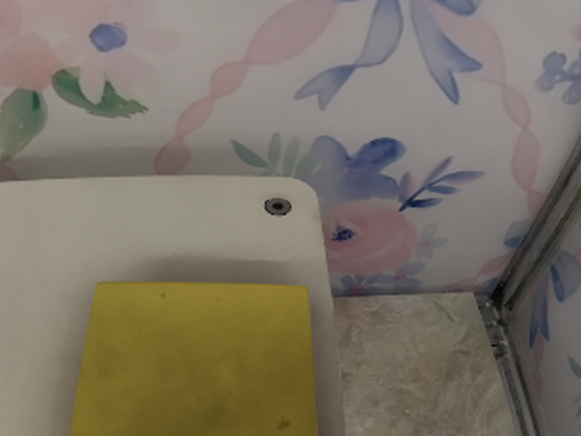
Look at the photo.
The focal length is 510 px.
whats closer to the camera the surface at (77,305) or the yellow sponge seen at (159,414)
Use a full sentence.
Between the surface at (77,305) and the yellow sponge seen at (159,414), the one that comes first in depth is the yellow sponge seen at (159,414).
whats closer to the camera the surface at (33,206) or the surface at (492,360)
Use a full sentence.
Between the surface at (33,206) and the surface at (492,360), the one that comes first in depth is the surface at (33,206).
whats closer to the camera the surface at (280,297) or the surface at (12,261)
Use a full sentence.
Between the surface at (280,297) and the surface at (12,261), the one that comes first in depth is the surface at (280,297).
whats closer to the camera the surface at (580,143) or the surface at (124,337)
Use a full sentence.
Between the surface at (580,143) and the surface at (124,337), the one that comes first in depth is the surface at (124,337).
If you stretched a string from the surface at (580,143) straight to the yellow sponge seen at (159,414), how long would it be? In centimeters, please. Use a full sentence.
The actual distance between the surface at (580,143) and the yellow sponge seen at (159,414) is close to 53.0 cm.
